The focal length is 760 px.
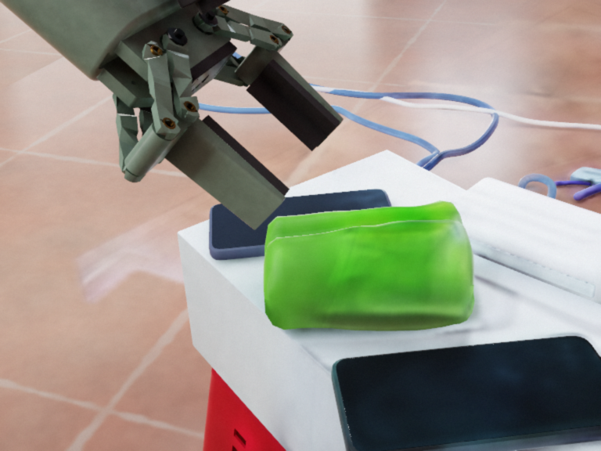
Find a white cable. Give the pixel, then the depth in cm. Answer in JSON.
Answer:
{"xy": [467, 109], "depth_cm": 167.5}

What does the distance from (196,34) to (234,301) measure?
24.6 centimetres

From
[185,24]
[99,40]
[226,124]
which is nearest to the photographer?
[99,40]

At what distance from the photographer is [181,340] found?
3.369ft

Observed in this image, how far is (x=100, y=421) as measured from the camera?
898 mm

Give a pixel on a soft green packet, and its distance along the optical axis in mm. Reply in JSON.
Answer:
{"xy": [412, 245], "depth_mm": 491}

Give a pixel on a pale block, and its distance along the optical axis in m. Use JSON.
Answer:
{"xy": [579, 174], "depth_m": 1.380}

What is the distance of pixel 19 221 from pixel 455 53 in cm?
126.8

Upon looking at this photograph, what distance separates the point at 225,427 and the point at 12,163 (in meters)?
1.070

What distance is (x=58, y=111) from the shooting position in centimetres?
179.3

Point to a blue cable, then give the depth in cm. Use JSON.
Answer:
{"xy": [426, 162], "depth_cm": 145.8}

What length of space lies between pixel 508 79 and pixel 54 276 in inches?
48.22

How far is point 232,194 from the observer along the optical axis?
0.337m

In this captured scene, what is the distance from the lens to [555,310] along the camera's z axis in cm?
50.1

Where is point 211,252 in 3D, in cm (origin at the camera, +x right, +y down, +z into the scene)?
(-6.8, 2.1, 57.9)

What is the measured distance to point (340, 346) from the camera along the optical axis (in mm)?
489

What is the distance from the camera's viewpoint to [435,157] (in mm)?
1427

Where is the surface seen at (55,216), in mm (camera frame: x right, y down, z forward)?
(-434, -16, 1343)

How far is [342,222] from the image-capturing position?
1.688 feet

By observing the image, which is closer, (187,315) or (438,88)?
(187,315)

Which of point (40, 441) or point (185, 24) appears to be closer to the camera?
point (185, 24)
